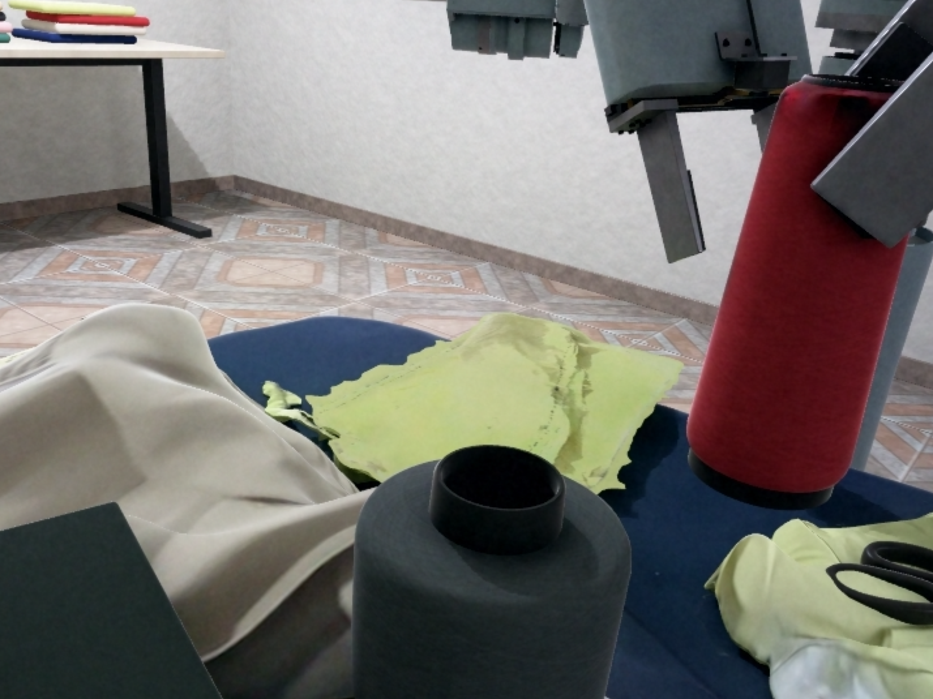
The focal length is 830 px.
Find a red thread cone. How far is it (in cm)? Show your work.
Position in the image: (788, 419)
Edge pixels: (752, 504), (864, 77)
Apparent size = √((864 - 752)² + (504 - 77)²) = 441 px
Physical size ≈ 13.9 cm
Distance from the camera = focal length × physical size / apparent size = 830 × 13.9 / 441 = 26.2 cm
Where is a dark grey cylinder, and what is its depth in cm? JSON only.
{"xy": [523, 655], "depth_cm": 19.1}
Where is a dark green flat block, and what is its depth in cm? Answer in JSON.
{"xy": [95, 630], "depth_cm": 23.8}
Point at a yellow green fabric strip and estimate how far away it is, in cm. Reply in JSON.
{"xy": [281, 410], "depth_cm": 57.9}
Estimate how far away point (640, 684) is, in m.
0.38
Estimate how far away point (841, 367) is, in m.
0.26
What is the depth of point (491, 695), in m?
0.20
